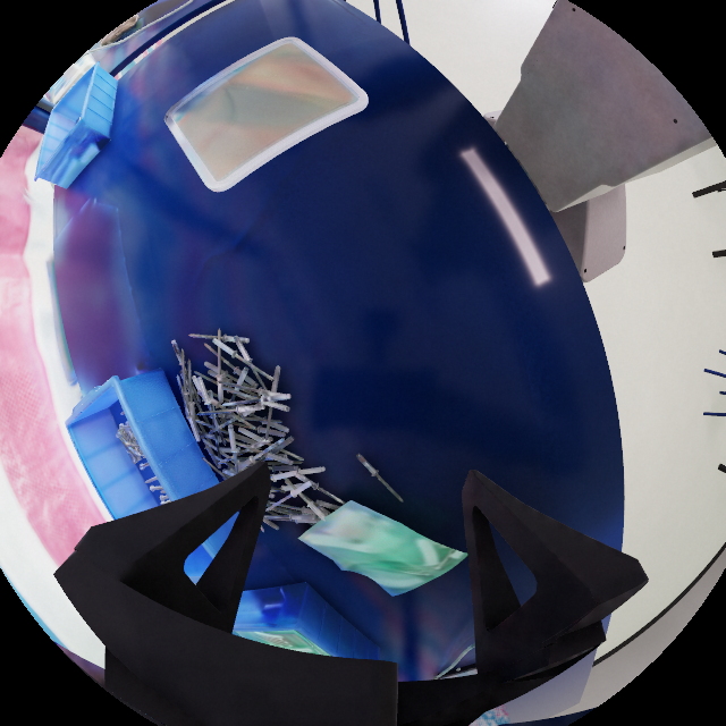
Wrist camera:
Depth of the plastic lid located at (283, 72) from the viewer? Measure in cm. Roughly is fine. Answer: Approx. 14 cm.
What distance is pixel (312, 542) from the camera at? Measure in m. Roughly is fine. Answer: Approx. 0.17 m.
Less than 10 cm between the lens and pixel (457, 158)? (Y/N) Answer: N.
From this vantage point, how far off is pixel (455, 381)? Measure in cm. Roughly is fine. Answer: Approx. 16 cm.
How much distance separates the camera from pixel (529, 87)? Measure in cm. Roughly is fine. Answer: Approx. 18 cm.
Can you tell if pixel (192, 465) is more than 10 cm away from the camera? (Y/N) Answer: Y.
